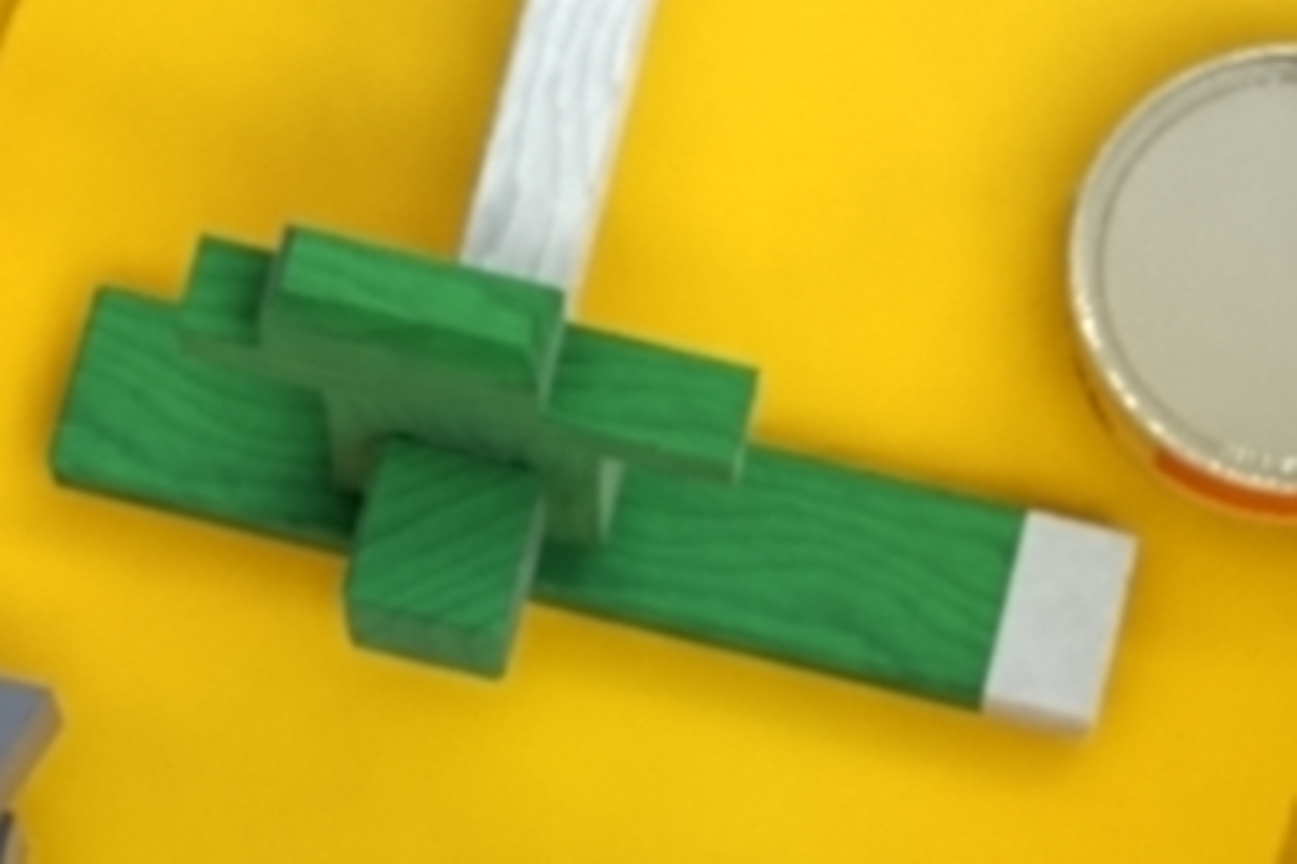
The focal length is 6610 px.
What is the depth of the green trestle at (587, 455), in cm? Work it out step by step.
Physical span ≈ 17.4 cm
Edge pixels: (83, 331), (1126, 589)
Span in the image = √((1126 - 83)² + (589 - 331)²) = 1074 px
Distance = focal length · physical span / span in the image = 6610 · 17.4 / 1074 = 107.1 cm
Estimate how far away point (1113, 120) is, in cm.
109.7
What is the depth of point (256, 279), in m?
1.004
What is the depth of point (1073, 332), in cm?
107.1
